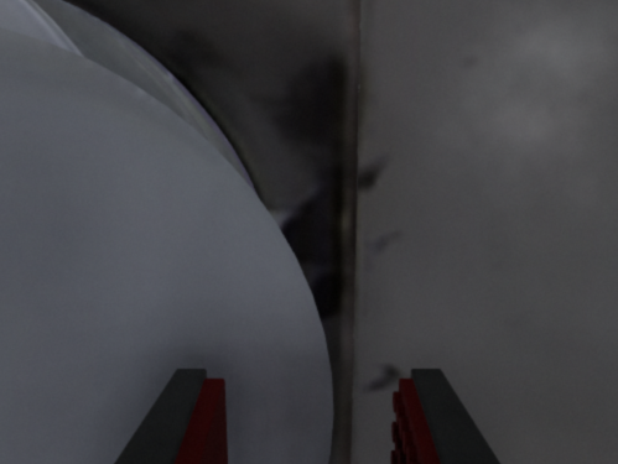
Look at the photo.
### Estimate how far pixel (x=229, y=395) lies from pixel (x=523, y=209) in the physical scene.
74 millimetres.

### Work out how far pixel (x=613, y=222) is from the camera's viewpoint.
144 millimetres.

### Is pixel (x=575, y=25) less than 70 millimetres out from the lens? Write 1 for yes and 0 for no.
0

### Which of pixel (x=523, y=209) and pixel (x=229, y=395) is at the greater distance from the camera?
Pixel (x=523, y=209).

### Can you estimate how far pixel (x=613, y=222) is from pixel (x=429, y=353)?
49 millimetres.

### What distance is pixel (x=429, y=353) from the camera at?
151 millimetres.

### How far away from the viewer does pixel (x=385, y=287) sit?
147 millimetres.

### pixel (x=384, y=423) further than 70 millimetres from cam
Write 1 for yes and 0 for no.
1

